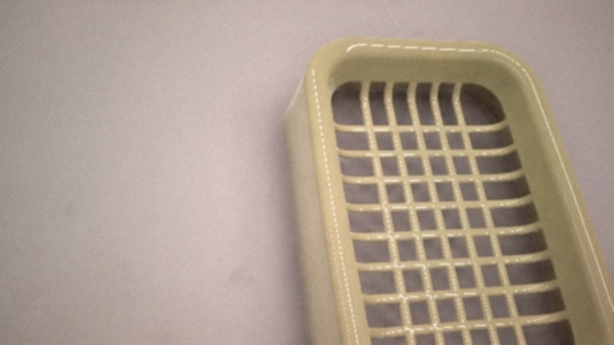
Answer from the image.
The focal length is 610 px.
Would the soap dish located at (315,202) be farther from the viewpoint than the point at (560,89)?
no
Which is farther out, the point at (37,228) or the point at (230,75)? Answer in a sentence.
Seen from the camera, of the point at (37,228) and the point at (230,75) the further one is the point at (230,75).
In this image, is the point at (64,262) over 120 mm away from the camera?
yes
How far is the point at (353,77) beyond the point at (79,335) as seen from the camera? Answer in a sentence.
Compared with the point at (79,335), the point at (353,77) is farther from the lens by 34 mm.
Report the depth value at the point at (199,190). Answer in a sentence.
From the lens, the point at (199,190) is about 203 mm away.
